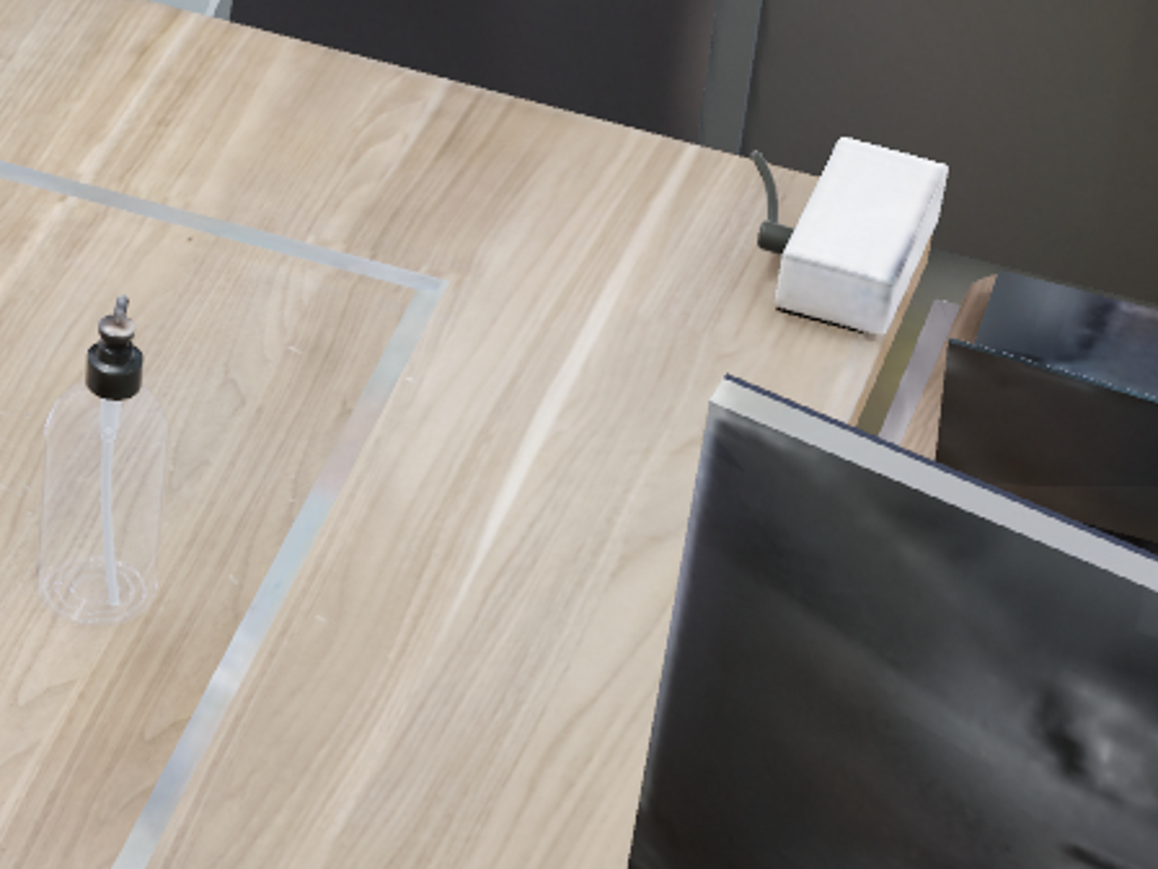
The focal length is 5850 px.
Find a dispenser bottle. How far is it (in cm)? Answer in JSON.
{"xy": [122, 536], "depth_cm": 327.5}
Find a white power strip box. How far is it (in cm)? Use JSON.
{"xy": [854, 259], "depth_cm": 360.4}
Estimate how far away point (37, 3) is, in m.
3.832
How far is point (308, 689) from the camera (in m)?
3.292
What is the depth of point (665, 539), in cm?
343.5
